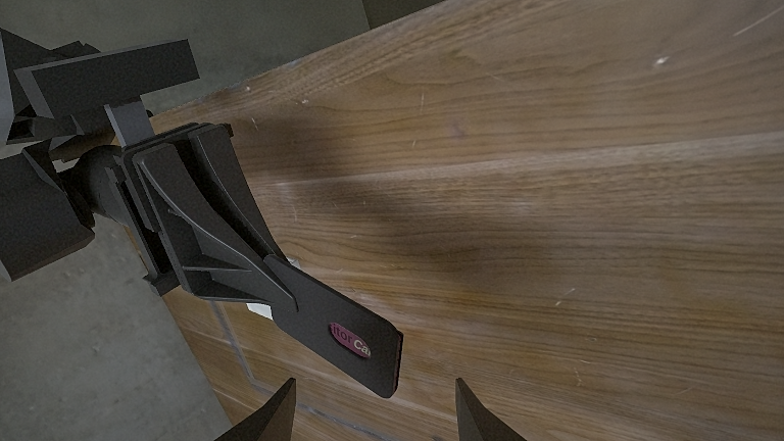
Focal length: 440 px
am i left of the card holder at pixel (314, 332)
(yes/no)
no
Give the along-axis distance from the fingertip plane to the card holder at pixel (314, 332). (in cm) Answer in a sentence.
In the pointing direction, the distance still to close between the jaws and the card holder at pixel (314, 332) is 6.4 centimeters.
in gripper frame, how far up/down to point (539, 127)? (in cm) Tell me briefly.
You'd move 13.2 centimeters up.
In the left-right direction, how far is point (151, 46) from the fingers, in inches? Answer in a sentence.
The left-right offset of point (151, 46) with respect to the end effector is 5.5 inches to the left.
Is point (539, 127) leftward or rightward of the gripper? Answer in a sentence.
Relative to the end effector, point (539, 127) falls on the right.
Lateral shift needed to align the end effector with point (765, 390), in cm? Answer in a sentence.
The side-to-side move that centers the gripper on point (765, 390) is 23.5 centimeters to the right.
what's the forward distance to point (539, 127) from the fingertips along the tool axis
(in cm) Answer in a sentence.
Along where the gripper points, the separation between its tips and point (539, 127) is 8.5 centimeters.
